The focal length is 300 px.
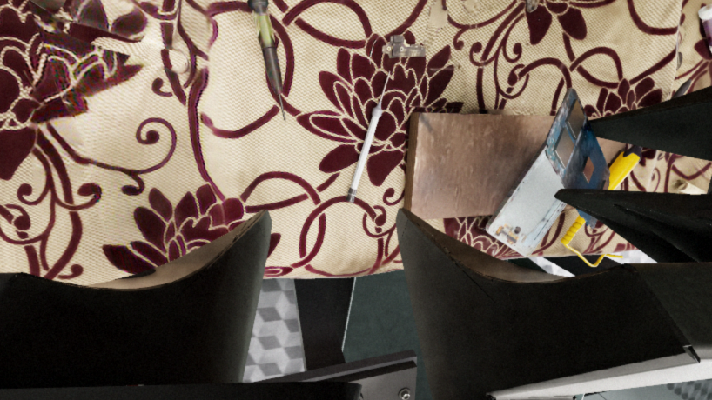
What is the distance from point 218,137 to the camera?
0.268m

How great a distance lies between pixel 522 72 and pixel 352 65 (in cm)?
20.4

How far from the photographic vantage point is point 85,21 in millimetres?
219

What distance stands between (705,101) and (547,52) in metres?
0.203

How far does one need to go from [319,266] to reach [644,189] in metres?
0.473

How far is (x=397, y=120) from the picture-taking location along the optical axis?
1.053 feet

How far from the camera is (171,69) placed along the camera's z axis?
0.815 feet

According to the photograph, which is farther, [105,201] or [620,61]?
[620,61]

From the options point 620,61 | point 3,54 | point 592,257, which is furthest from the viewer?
point 592,257

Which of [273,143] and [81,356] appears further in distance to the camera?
[273,143]

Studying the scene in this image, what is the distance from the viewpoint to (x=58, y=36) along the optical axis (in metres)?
0.218

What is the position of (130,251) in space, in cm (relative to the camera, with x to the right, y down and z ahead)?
(-22.0, 4.9, 28.7)

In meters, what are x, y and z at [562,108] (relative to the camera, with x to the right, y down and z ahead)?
(0.137, -0.062, 0.204)

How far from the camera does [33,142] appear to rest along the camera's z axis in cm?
23.8

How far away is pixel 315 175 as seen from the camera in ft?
1.010

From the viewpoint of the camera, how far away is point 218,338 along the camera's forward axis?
9.1 centimetres

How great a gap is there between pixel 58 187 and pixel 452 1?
40.6cm

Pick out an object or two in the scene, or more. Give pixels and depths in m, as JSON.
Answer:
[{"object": "brown wooden board", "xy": [457, 165], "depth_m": 0.336}, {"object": "blue rectangular panel", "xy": [578, 136], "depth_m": 0.222}]
